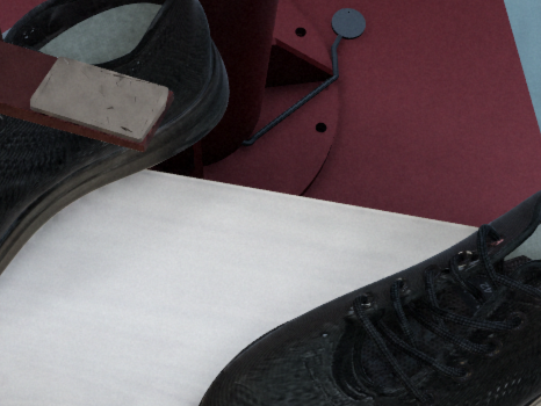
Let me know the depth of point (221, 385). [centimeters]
68.0 centimetres
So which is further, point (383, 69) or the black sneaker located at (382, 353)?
point (383, 69)
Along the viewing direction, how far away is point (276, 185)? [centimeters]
114.1 centimetres
